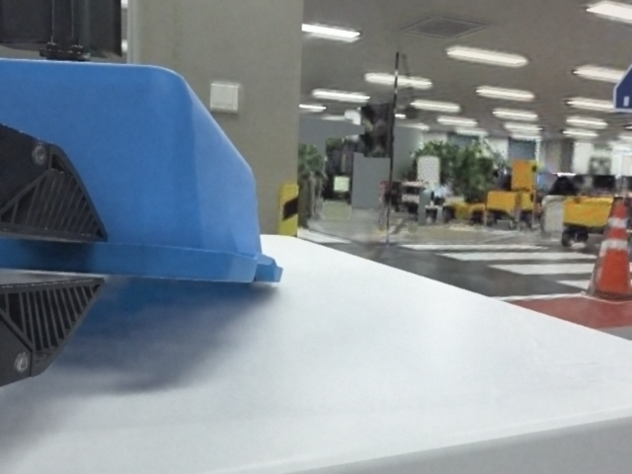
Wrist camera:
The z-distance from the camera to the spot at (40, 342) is 15 cm.
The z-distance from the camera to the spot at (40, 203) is 15 cm.
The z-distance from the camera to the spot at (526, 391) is 22 cm.
